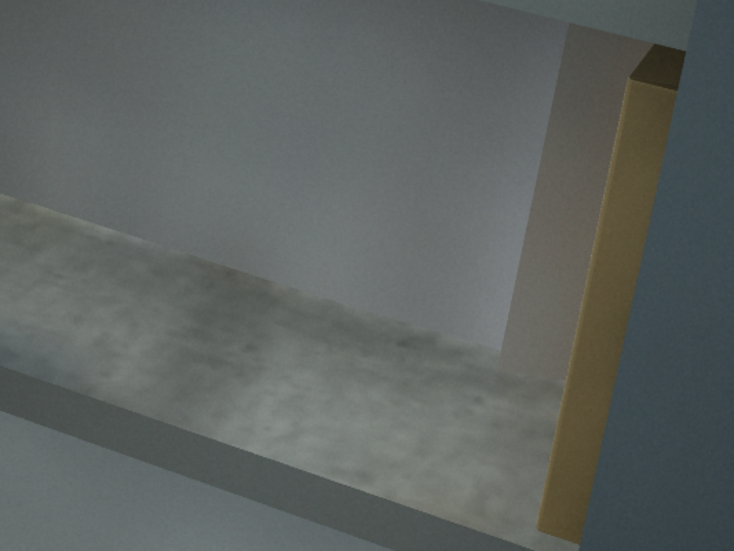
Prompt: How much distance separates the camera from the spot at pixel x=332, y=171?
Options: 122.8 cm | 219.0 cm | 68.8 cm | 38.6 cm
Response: 122.8 cm

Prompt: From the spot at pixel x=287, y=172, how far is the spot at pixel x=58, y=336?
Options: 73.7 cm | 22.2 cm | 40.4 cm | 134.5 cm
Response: 22.2 cm

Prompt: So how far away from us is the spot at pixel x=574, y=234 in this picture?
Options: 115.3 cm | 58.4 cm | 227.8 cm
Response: 115.3 cm

